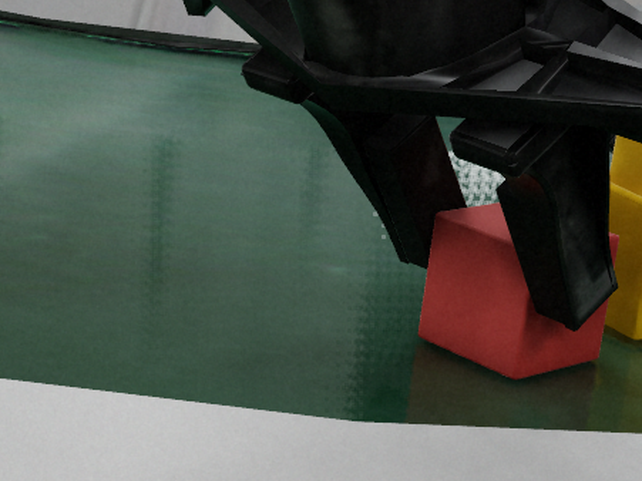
Prompt: Find the distance between point (19, 77) and point (400, 420).
[A] 0.19 m [B] 0.11 m [C] 0.06 m [D] 0.34 m
Response: D

Prompt: Find the distance between point (410, 24) and point (278, 295).
[A] 0.14 m [B] 0.03 m [C] 0.08 m [D] 0.05 m
Response: A

Prompt: Find the distance between point (40, 259) and point (37, 325).
[A] 0.17 m [B] 0.05 m [C] 0.10 m [D] 0.31 m
Response: B

Prompt: distance camera point (400, 420)
[A] 0.23 m [B] 0.11 m [C] 0.50 m [D] 0.05 m
Response: C

Prompt: Give me the depth of point (19, 77).
[A] 0.18 m [B] 0.38 m [C] 0.79 m
Response: C

Prompt: Compute the depth of point (278, 295) in camera coordinates.
[A] 0.58 m [B] 0.95 m [C] 1.54 m
Response: A

